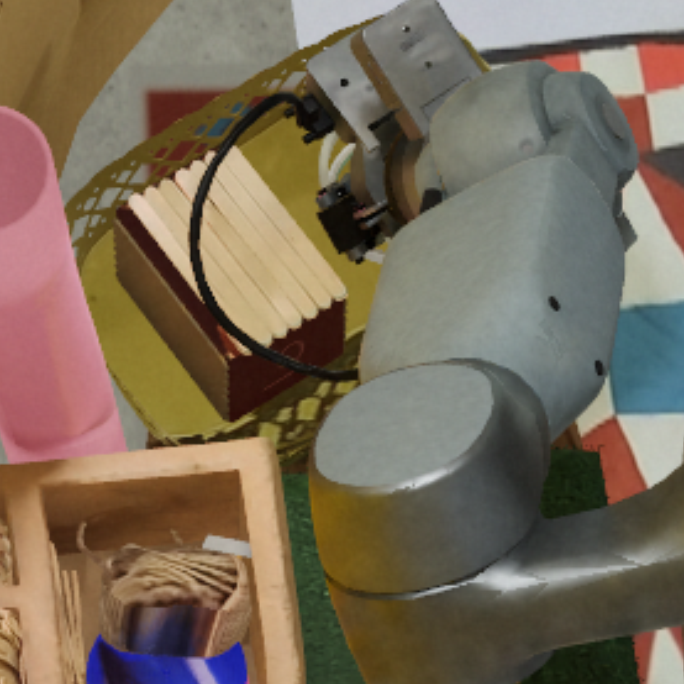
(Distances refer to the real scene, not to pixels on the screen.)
**Tell me how far it is between the point at (55, 154) and the point at (92, 55). Reply in plain English.**
A string stretched from the point at (55, 154) to the point at (92, 55) would measure 0.06 m.

**how far is it the point at (134, 379) to the point at (127, 507)
Reply in plain English.**
In the real scene, the point at (134, 379) and the point at (127, 507) are separated by 0.21 m, point to point.

**in the picture how much farther away the point at (92, 55) is than the point at (127, 507)
Reply in plain English.**
The distance from the camera to the point at (92, 55) exceeds that to the point at (127, 507) by 0.44 m.

**When you look at this picture and think about how far things are from the camera, which would you say is nearer, the point at (327, 18) or the point at (248, 618)? Reply in plain English.**
In the comparison between the point at (327, 18) and the point at (248, 618), the closer to the camera is the point at (248, 618).

